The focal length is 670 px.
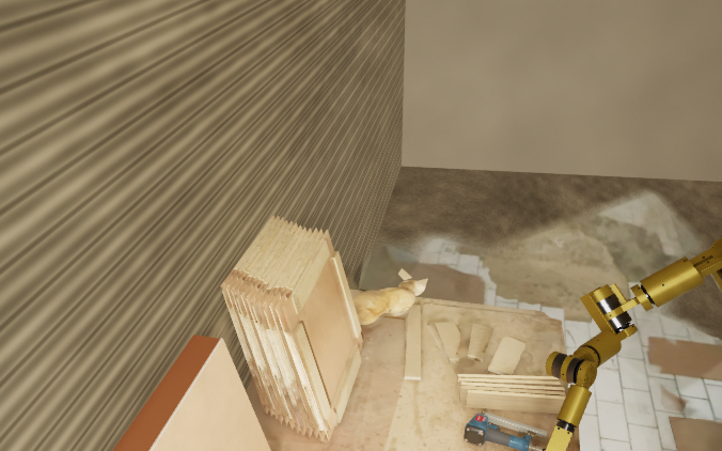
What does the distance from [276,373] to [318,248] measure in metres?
0.388

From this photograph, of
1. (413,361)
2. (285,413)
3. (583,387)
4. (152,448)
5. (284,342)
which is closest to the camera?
(152,448)

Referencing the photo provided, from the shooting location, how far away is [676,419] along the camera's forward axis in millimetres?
3129

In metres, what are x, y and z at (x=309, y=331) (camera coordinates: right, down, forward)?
(-0.143, 0.293, 1.826)

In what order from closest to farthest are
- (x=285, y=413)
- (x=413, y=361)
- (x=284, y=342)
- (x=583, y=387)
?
(x=583, y=387) → (x=284, y=342) → (x=285, y=413) → (x=413, y=361)

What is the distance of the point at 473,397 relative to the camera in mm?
1970

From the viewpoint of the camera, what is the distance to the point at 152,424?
1.314 metres

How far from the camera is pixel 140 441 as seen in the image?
1.271 metres

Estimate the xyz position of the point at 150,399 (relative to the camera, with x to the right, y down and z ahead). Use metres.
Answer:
(-0.448, 0.369, 1.383)

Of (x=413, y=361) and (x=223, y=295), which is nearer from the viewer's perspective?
(x=223, y=295)

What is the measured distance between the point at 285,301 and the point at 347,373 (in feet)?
1.354

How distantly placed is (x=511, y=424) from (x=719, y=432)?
1681 mm

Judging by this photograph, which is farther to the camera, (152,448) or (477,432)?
(477,432)

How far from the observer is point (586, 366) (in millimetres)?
1627

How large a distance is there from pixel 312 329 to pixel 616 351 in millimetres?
795

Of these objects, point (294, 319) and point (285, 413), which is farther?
point (285, 413)

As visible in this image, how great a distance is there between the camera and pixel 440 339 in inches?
89.79

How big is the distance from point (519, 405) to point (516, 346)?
0.976 ft

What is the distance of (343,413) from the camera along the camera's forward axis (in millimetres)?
1954

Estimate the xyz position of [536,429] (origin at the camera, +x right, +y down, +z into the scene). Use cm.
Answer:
(48.7, 56.9, 188.4)

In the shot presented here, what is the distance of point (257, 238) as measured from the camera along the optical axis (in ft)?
6.617

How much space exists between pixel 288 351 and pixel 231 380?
0.702ft

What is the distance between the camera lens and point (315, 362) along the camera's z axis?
1.803 meters
